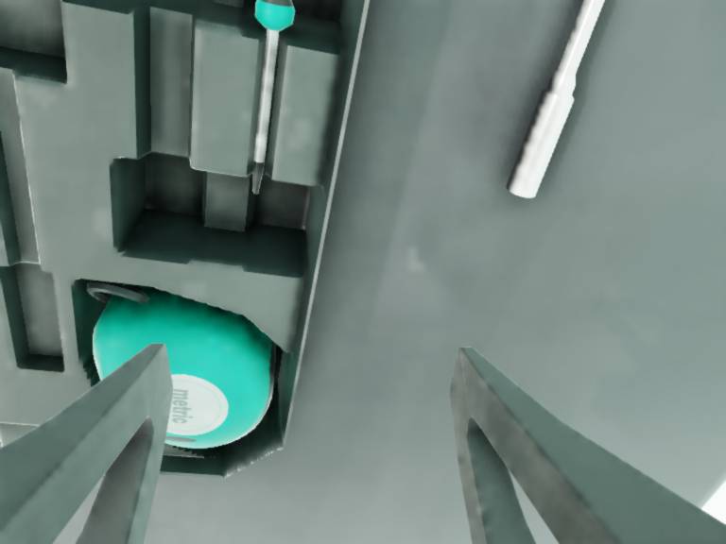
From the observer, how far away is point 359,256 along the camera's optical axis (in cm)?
20.8

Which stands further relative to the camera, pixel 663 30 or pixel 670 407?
pixel 670 407

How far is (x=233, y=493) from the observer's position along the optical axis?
0.930 feet

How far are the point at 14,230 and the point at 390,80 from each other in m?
0.120

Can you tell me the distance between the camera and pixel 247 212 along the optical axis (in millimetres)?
182

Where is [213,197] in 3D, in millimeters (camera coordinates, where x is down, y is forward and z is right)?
(-24, 178, -48)

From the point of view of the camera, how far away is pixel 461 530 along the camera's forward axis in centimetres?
31.7

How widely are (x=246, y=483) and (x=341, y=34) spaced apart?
0.722 feet

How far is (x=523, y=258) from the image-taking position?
0.214m

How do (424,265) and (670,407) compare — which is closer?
(424,265)

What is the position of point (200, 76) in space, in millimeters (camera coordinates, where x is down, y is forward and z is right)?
(-49, 138, -40)

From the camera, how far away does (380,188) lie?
19.3 centimetres

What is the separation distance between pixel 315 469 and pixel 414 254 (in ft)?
0.434

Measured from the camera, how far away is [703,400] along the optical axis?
0.268 meters

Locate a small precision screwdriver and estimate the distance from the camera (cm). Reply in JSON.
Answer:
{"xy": [272, 19], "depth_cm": 13.2}

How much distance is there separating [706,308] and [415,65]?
164mm

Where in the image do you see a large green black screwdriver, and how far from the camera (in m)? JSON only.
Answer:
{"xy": [540, 138], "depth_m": 0.170}

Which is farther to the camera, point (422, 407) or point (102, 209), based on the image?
point (422, 407)

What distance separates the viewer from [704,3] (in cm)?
16.6
